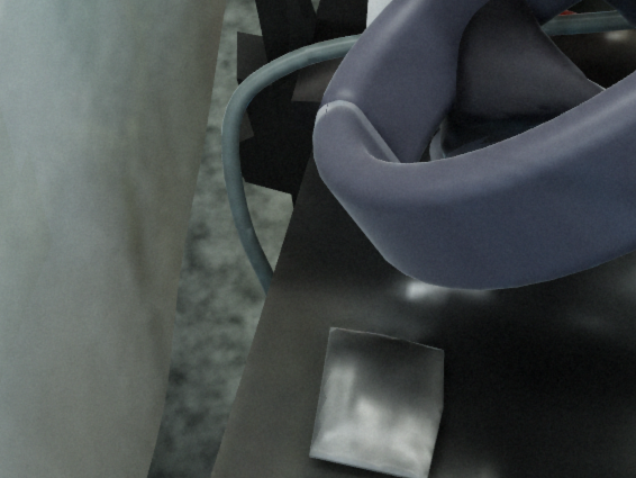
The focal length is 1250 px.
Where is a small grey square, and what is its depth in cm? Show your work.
Pixel: (393, 400)
Endpoints: (320, 391), (441, 416)
Apparent span = √((441 - 320)² + (416 - 391)²) = 124 px
Physical span ≈ 3.2 cm
Depth = focal length × physical span / apparent span = 1250 × 3.2 / 124 = 32.3 cm
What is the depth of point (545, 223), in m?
0.176
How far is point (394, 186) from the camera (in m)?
0.186
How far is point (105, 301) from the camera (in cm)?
50.1
